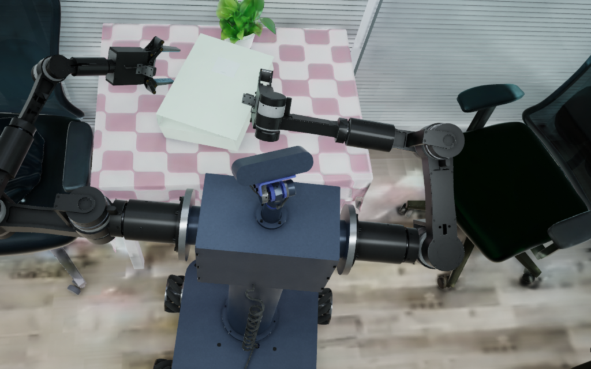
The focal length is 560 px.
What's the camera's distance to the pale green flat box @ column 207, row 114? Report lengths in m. 1.57 metres
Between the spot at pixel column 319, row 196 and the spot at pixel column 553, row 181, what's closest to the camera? the spot at pixel column 319, row 196
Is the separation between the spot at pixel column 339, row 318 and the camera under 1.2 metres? no
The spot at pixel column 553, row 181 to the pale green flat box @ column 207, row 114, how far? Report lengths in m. 1.39 metres
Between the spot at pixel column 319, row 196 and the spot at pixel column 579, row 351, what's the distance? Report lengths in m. 1.69 metres
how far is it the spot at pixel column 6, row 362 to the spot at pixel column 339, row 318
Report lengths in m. 1.25 metres
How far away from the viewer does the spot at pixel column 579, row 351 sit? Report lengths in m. 2.32 metres
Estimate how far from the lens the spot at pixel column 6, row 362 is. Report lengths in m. 2.02 metres
